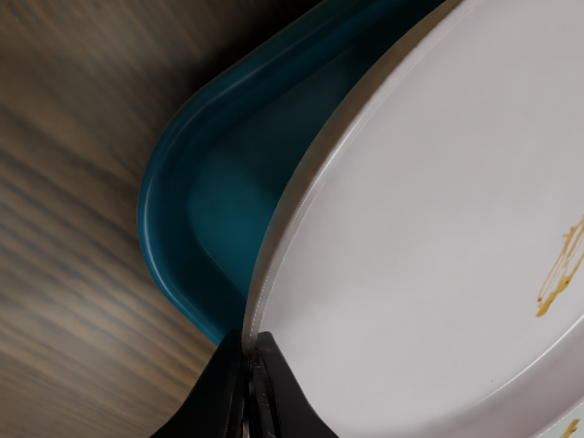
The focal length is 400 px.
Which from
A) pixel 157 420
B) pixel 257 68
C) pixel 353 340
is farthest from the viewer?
pixel 157 420

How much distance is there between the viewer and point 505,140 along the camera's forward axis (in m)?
0.113

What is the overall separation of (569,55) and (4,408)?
21.6 centimetres

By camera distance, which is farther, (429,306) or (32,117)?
(429,306)

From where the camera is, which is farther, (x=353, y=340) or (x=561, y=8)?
(x=353, y=340)

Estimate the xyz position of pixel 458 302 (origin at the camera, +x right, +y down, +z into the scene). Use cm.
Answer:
(5.6, 2.8, 13.9)

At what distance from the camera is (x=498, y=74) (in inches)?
3.99

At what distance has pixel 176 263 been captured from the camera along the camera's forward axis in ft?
0.401

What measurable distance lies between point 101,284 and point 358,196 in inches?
3.69

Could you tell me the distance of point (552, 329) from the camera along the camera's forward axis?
178mm

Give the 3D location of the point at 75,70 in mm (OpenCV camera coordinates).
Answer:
(-58, -40, 104)

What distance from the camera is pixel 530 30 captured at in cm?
10.0

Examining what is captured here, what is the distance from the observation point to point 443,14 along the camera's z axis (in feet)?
0.215

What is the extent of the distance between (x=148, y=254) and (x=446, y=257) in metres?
0.089

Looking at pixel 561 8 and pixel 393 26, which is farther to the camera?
pixel 393 26

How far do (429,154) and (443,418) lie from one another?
0.126m

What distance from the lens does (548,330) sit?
0.580ft

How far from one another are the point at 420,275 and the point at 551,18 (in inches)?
2.80

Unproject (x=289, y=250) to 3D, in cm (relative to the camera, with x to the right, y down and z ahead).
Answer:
(-0.1, 0.8, 9.7)

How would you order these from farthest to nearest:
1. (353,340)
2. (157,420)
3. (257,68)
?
(157,420), (353,340), (257,68)

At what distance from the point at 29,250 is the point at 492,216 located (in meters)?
0.143

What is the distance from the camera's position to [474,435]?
17.3 centimetres

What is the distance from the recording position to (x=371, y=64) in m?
0.128
